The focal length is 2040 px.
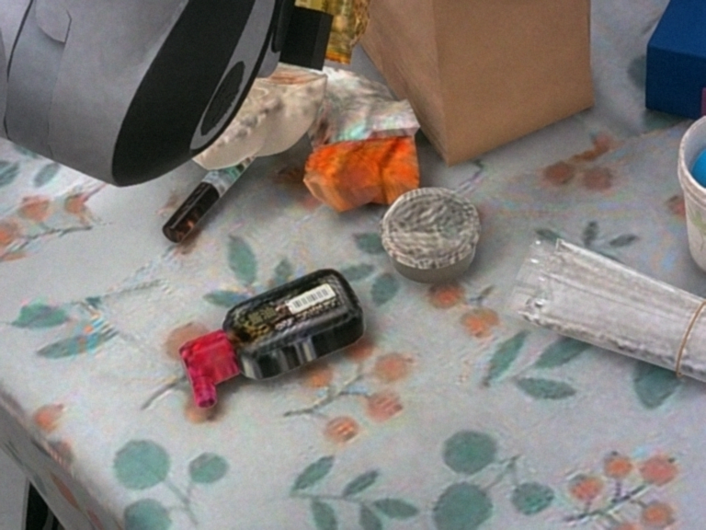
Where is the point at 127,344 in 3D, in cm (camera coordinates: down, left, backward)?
(4.7, 13.4, -120.7)

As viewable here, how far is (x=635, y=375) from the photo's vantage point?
116.1 cm

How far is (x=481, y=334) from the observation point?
1.189 metres

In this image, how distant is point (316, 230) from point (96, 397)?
0.173m

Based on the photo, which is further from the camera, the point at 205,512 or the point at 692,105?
the point at 692,105

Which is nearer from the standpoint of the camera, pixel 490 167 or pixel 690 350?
pixel 690 350

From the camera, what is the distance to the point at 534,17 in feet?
4.014

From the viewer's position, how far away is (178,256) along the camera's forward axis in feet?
4.091

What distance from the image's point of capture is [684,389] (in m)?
1.152

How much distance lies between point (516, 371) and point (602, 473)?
3.33 inches

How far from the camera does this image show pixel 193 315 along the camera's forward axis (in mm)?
1217

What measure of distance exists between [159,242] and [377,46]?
19.2 cm

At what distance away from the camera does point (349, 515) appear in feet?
3.671

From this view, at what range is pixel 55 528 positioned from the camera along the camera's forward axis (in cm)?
198.1

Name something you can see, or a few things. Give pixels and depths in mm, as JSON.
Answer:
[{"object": "dark bottle", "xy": [321, 316], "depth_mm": 1170}]

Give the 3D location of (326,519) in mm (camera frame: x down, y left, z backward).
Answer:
(139, 14, -1119)

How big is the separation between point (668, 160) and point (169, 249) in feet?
1.026

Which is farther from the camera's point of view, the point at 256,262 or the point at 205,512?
the point at 256,262
